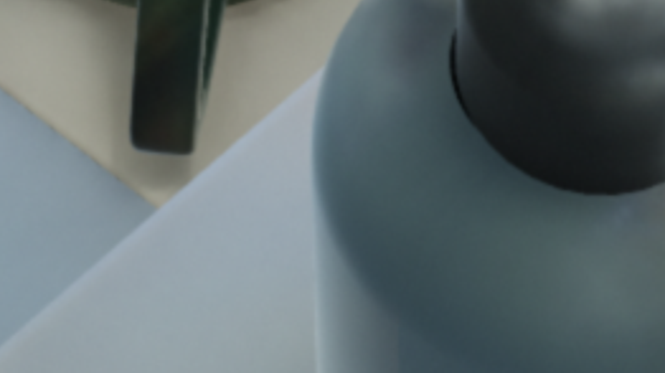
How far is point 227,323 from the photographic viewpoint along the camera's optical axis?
51.8 centimetres

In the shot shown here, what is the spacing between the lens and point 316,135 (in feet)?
1.374

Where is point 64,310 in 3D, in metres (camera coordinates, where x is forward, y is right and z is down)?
(0.520, -0.042, 0.019)

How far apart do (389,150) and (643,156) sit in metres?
0.033

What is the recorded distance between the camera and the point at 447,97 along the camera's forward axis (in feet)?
1.325

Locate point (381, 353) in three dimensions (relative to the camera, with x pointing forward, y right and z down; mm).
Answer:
(423, 6, 21)

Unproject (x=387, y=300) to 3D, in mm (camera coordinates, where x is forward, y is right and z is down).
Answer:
(411, 7, 14)

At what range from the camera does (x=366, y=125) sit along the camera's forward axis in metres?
0.407

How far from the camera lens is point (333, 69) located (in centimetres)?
41.7

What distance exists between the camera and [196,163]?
669 millimetres

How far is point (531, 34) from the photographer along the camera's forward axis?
383mm

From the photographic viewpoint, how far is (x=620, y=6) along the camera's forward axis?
14.81 inches

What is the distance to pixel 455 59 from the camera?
0.412 metres
